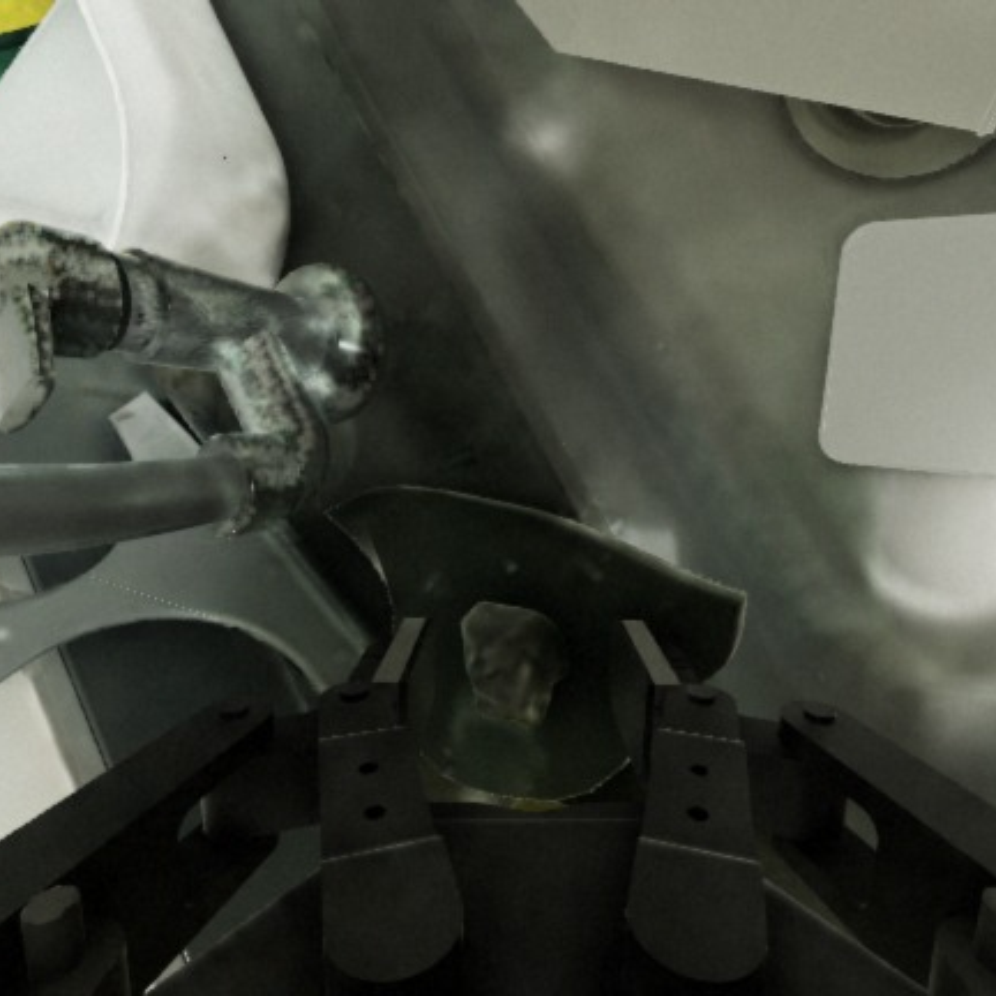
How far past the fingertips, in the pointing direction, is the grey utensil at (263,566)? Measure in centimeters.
roughly 6.8 centimeters
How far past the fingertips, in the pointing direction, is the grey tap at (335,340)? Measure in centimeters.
roughly 6.3 centimeters
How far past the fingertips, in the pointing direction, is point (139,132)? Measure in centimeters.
roughly 4.1 centimeters
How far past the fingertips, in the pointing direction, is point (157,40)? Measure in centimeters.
roughly 6.5 centimeters
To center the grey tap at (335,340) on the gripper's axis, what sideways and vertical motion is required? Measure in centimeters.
5.8 centimeters to the left; 8.0 centimeters up
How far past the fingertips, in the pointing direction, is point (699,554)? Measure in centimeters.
roughly 9.1 centimeters
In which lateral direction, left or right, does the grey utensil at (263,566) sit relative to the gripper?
left
